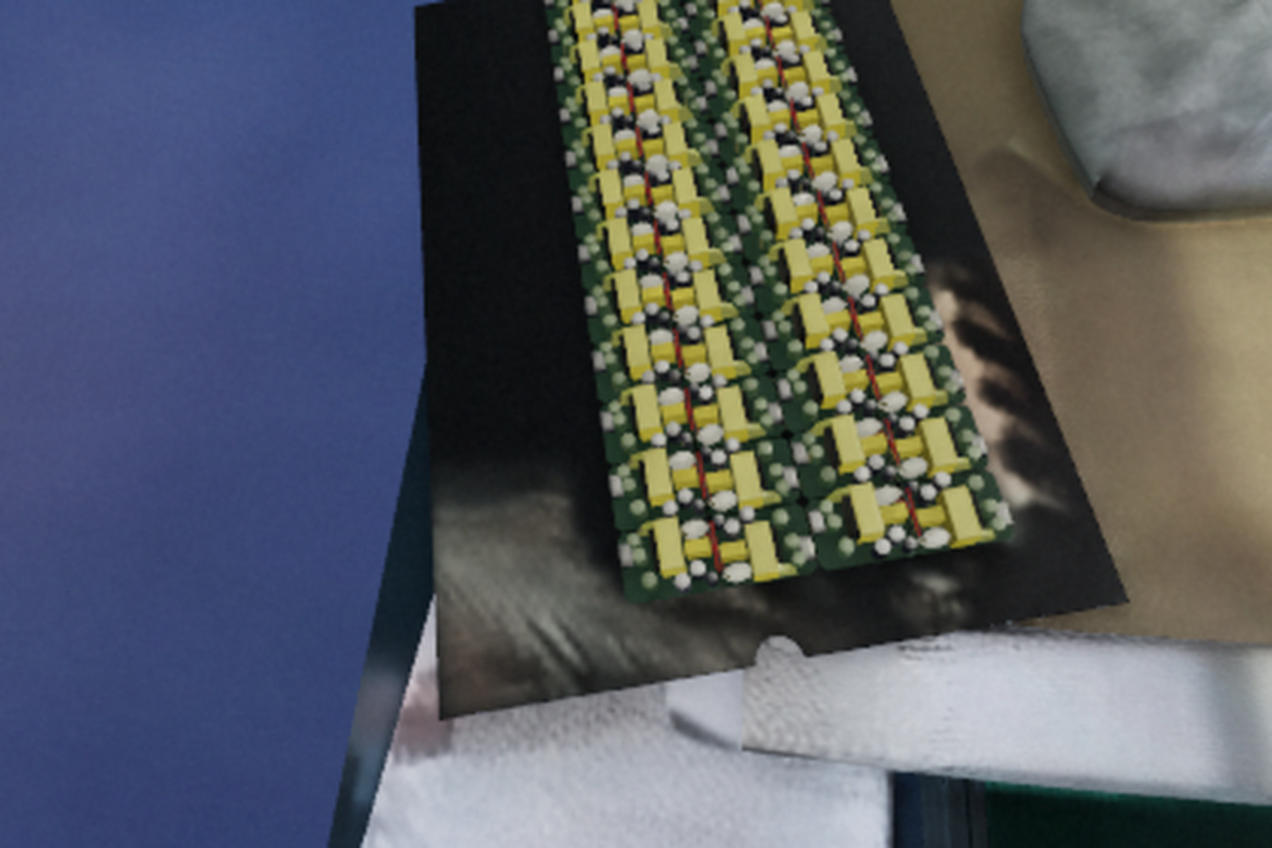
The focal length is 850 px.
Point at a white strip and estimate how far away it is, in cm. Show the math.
Location: (852, 710)
Edge pixels: (1254, 805), (1267, 645)
Size in pixels = √((1267 − 1254)² + (805 − 645)²) = 161 px
Actual size ≈ 6.9 cm
Distance = focal length × actual size / size in pixels = 850 × 6.9 / 161 = 36.4 cm
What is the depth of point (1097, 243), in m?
0.51
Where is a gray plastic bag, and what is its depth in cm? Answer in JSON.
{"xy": [1240, 31], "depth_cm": 48.0}
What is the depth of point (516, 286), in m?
0.52
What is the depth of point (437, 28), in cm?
62.3
